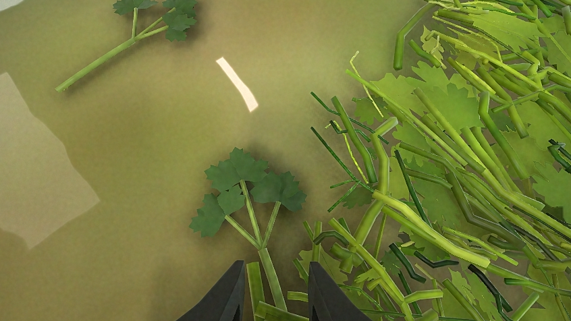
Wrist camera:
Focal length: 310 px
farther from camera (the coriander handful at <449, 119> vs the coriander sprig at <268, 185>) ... the coriander handful
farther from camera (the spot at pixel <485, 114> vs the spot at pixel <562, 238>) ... the spot at pixel <485, 114>
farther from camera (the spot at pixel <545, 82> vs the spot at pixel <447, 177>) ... the spot at pixel <545, 82>
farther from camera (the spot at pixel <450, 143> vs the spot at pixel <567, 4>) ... the spot at pixel <567, 4>
